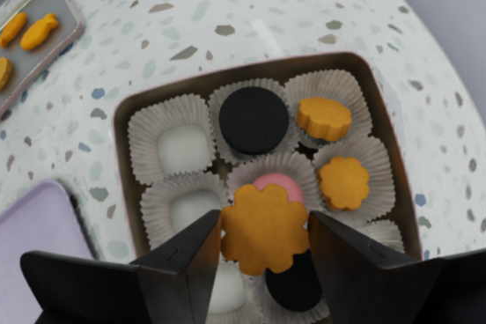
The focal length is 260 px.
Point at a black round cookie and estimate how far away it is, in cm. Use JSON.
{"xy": [257, 119], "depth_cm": 16.2}
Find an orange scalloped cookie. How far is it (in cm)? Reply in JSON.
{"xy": [250, 233], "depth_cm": 10.8}
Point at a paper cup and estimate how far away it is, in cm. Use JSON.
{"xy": [172, 147], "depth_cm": 19.7}
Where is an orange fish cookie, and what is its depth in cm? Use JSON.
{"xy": [30, 36], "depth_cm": 19.3}
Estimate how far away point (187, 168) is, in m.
0.195
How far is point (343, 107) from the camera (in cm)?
18.2
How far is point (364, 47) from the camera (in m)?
0.214
